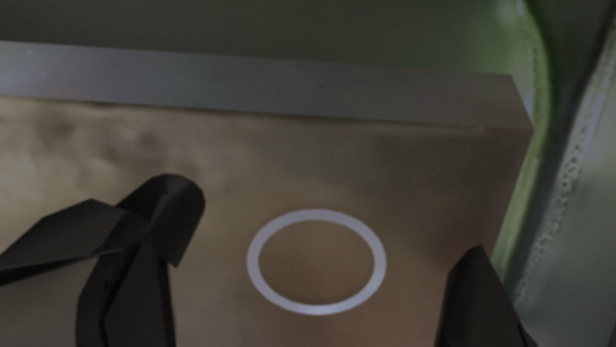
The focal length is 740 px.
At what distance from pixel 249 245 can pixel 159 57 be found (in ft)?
0.127

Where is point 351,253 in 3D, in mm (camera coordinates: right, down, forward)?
(8, 15, 139)

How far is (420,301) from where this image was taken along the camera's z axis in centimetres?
14.6

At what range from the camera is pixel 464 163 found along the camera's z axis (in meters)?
0.127

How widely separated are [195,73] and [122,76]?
1.3 centimetres

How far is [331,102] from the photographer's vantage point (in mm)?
126

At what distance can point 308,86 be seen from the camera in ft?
0.428

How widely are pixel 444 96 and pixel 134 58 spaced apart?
56mm

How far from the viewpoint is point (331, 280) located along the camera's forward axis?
0.471 ft

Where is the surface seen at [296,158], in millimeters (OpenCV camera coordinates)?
(-2, -3, 127)

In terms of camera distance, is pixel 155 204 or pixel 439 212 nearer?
pixel 155 204

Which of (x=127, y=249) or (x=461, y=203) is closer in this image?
(x=127, y=249)

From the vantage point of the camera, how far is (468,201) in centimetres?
13.2

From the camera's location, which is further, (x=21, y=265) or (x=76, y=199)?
(x=76, y=199)

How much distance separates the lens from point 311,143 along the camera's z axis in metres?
0.126

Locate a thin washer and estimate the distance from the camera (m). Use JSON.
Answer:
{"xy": [260, 241], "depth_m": 0.136}

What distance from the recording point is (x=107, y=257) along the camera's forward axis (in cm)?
9.1

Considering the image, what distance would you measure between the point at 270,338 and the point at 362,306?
0.069ft
